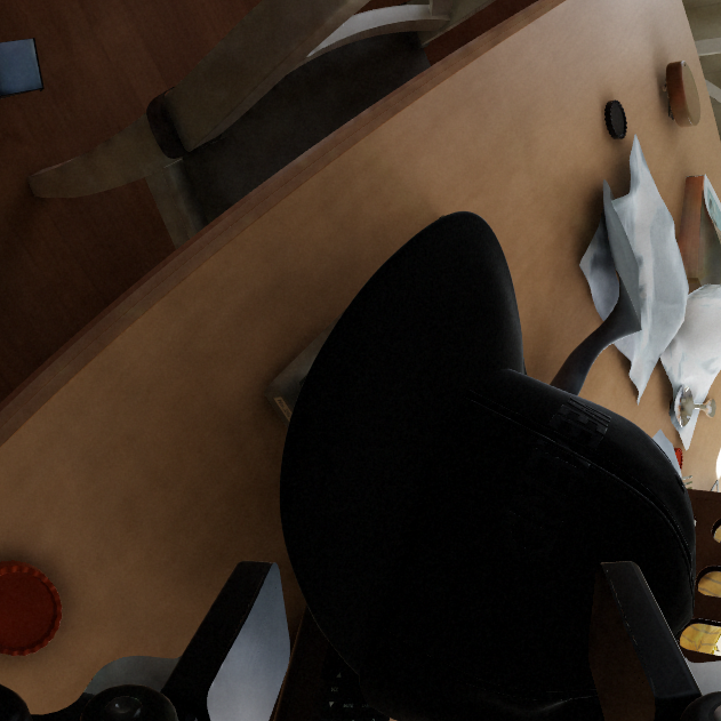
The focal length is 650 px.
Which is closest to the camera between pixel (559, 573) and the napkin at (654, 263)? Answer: pixel (559, 573)
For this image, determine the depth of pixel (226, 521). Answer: 25.2 cm
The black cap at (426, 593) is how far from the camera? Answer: 22.5 cm
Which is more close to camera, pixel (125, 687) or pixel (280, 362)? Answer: pixel (125, 687)
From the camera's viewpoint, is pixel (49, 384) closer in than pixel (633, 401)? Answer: yes
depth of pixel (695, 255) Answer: 56.5 cm
